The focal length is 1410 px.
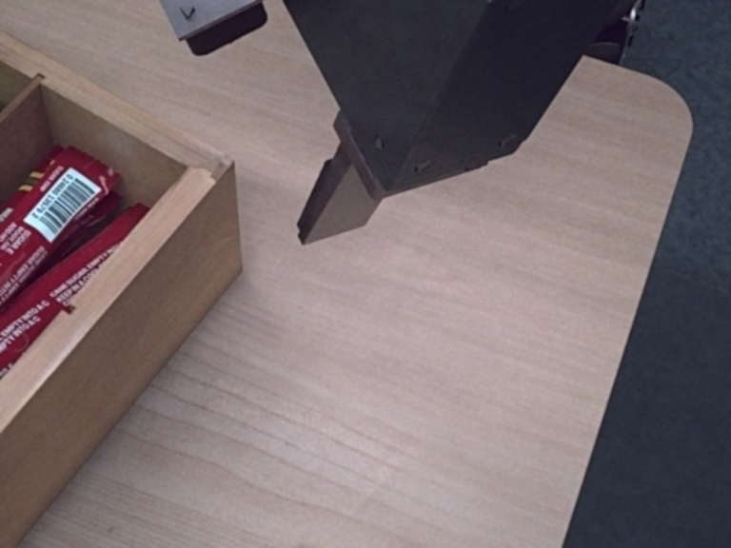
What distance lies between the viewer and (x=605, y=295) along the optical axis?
560mm

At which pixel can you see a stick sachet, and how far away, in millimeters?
(33, 232), 497 millimeters

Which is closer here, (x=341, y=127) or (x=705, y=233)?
(x=341, y=127)

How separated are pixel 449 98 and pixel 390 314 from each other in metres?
0.22

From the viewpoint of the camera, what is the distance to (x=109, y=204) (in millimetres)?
534

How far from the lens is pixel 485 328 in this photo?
550 mm

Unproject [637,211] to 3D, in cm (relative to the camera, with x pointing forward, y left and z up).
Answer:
(58.1, -11.2, 2.6)

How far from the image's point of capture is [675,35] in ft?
4.96

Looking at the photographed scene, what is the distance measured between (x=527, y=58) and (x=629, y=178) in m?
0.26

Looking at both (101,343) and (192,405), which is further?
(192,405)

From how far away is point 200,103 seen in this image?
1.970 feet

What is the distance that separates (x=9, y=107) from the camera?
0.50 m

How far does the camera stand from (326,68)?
382 mm

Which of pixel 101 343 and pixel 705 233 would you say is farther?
pixel 705 233

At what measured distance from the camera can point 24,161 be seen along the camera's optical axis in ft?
1.73

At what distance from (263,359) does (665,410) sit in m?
0.81

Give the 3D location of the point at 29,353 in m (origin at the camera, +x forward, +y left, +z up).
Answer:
(0.452, 0.108, -0.026)

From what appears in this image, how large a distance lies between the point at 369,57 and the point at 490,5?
0.195 ft
